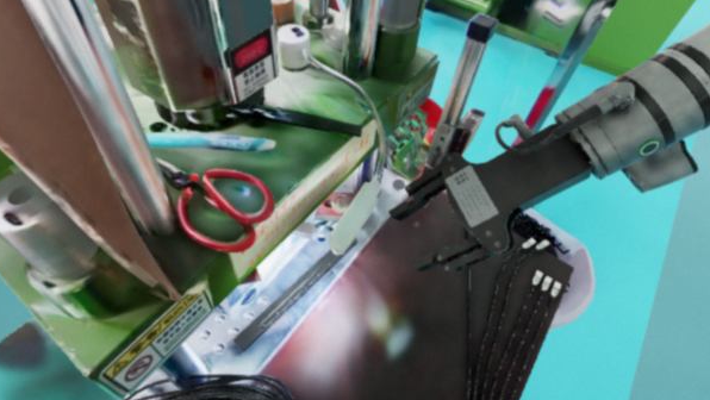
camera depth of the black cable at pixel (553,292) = 56.8 cm
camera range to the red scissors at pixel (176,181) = 31.6 cm
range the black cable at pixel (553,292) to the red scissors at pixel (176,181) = 50.3 cm
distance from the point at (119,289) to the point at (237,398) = 20.0 cm
